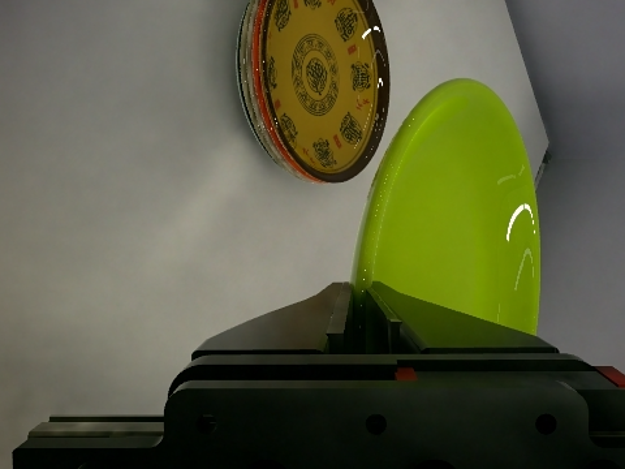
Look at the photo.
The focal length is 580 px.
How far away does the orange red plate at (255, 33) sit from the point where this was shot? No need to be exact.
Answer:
The orange red plate at (255, 33) is at a depth of 35 cm.
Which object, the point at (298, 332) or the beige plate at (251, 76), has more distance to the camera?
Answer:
Ranking the point at (298, 332) and the beige plate at (251, 76) by depth, the farther comes out as the beige plate at (251, 76).
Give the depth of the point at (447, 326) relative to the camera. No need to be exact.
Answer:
Along the camera's viewing axis, the point at (447, 326) is 10 cm out.
